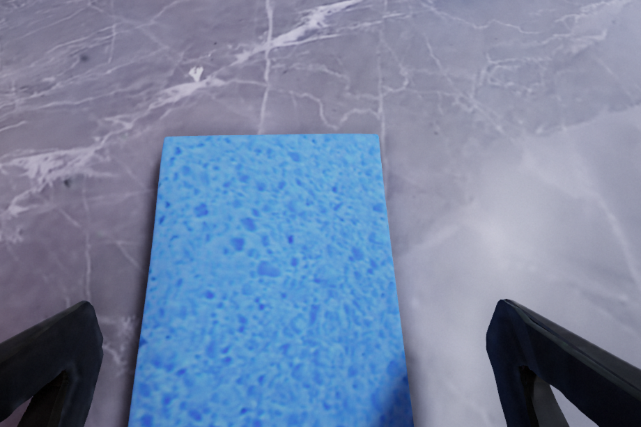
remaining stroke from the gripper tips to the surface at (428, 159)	3.0 inches
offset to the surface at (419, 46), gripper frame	Right: 2.1 inches; up: 1.8 inches; forward: 4.8 inches
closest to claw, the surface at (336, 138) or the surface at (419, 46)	The surface at (336, 138)
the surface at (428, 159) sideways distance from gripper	Right: 2.0 inches
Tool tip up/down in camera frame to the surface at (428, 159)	Up
